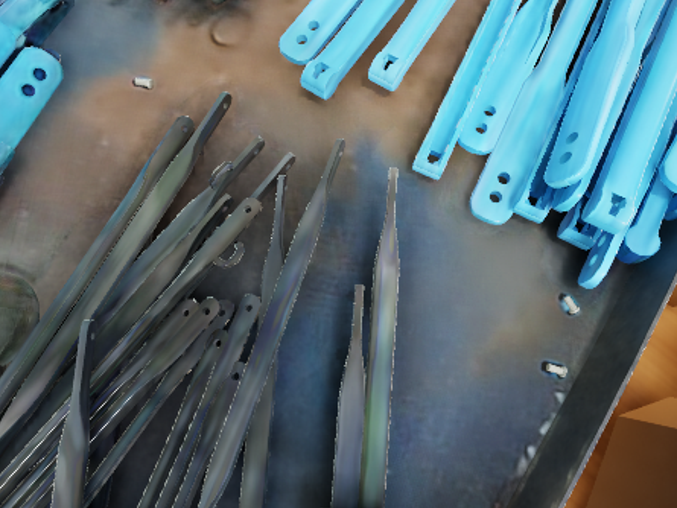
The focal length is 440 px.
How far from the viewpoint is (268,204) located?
0.422 ft

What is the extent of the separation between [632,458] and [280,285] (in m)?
0.696

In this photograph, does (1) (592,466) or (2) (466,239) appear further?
(1) (592,466)

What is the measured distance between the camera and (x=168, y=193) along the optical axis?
12.3 centimetres

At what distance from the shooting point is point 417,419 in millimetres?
112

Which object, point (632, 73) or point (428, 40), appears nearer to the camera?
point (632, 73)

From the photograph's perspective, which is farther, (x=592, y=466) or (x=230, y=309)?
(x=592, y=466)

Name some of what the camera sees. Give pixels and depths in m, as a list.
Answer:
- blue strip (19,95): 0.134 m
- gray strip (225,362): 0.114 m

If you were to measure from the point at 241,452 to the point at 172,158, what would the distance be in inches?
3.22

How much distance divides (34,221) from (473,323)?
128 millimetres

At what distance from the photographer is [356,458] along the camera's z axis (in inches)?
3.83

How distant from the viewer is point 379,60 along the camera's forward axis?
12.6 centimetres

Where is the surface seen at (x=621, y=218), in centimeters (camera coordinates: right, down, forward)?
(6.5, -0.8, 10.0)

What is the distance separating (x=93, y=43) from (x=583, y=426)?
177 millimetres

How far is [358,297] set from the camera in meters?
0.105

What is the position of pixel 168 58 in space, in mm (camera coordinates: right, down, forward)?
(-53, -62, 142)

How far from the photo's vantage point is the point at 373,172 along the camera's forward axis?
0.423 feet

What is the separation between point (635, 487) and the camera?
56.7 cm
